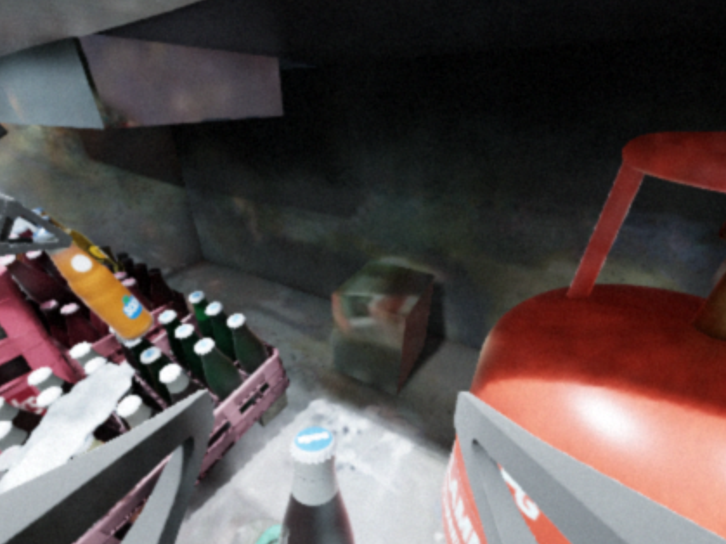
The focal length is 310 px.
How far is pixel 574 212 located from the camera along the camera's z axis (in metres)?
0.634

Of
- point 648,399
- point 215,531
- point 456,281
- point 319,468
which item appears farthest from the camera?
point 456,281

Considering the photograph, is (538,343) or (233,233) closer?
(538,343)

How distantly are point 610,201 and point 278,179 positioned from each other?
0.828 metres

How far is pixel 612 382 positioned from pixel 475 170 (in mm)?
536

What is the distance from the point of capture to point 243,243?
1.125 meters

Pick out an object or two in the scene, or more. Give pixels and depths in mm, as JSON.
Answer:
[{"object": "box", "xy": [390, 340], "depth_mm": 642}]

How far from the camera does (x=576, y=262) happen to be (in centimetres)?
66.8

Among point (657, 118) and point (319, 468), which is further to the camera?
point (657, 118)

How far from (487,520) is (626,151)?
254 millimetres

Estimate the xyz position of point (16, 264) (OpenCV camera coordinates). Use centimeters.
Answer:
(-66.9, -1.5, 54.6)

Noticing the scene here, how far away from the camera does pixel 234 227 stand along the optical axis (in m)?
1.111

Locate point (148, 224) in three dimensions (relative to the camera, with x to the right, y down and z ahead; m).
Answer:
(-0.765, -0.167, 1.047)

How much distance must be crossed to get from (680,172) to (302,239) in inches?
34.64

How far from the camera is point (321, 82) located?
2.450 feet

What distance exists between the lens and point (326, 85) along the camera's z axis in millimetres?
745

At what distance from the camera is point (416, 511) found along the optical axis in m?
0.507

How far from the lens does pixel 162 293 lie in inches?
29.39
